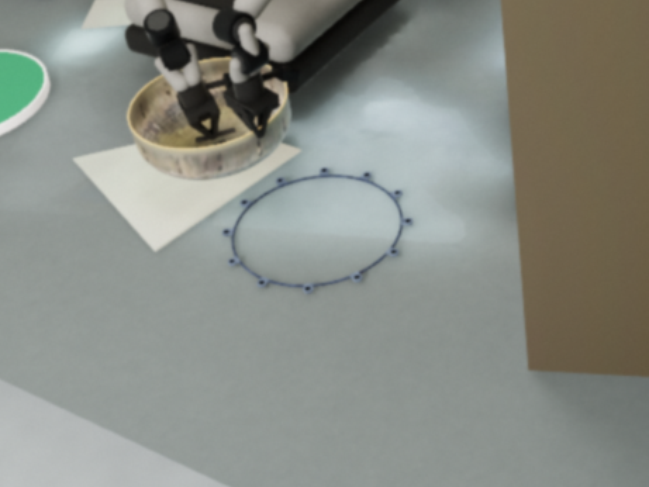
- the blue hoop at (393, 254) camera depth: 2.49 m
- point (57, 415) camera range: 2.31 m
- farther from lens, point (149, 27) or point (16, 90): Point (16, 90)
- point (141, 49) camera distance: 3.05 m
